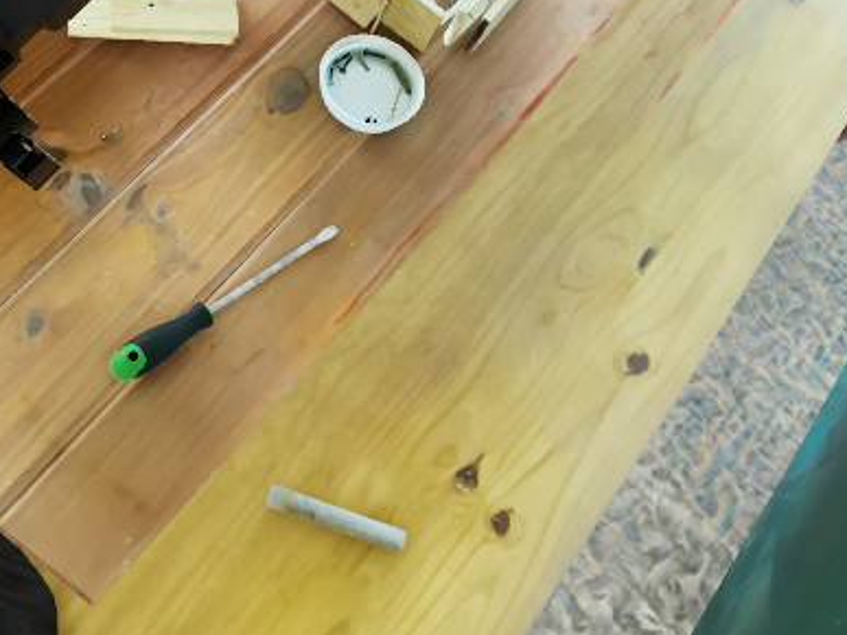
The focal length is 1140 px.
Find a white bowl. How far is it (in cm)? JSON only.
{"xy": [368, 97], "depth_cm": 109.2}
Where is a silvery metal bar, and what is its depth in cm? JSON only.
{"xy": [314, 511], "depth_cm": 107.7}
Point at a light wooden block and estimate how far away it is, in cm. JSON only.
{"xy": [202, 1], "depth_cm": 108.1}
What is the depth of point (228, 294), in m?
0.970
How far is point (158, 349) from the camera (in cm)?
92.0
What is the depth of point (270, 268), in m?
0.991
